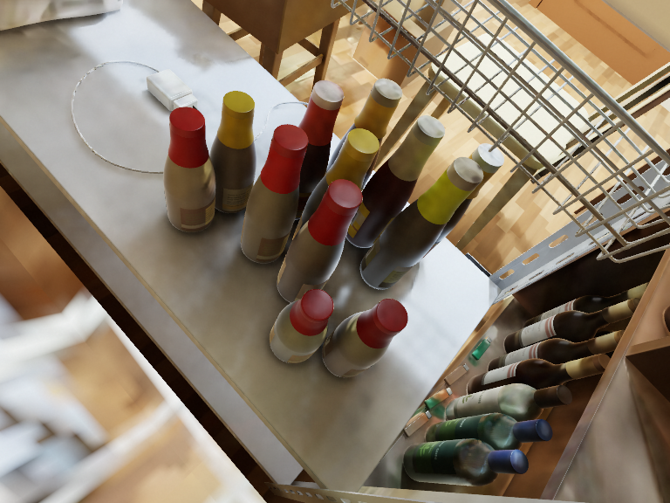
1. Before I do anything, I need to know how wide the sauce bottle @ 263,246 is.
Around 5.0 centimetres.
2. The wire basket @ 557,56 — depth?
Around 24.3 centimetres.
3. Is the sauce bottle @ 263,246 or is the chair @ 496,202 the farther one from the camera?
The chair.
